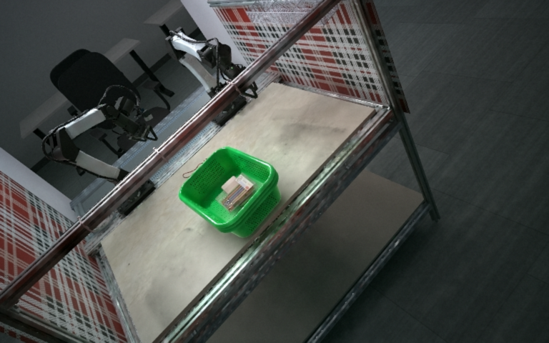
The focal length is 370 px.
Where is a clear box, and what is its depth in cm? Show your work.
Position in the image: (240, 182)
Edges: (222, 206), (250, 178)
Span in the image = sqrt((250 - 222)^2 + (206 - 178)^2) = 40 px
Actual span ≈ 13.8 cm
Distance = focal length * actual span / span in the image = 370 * 13.8 / 40 = 127.7 cm
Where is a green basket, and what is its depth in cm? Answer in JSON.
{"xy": [246, 211], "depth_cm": 114.8}
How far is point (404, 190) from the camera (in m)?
1.797
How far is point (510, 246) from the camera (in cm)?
155.6
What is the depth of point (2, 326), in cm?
82.2
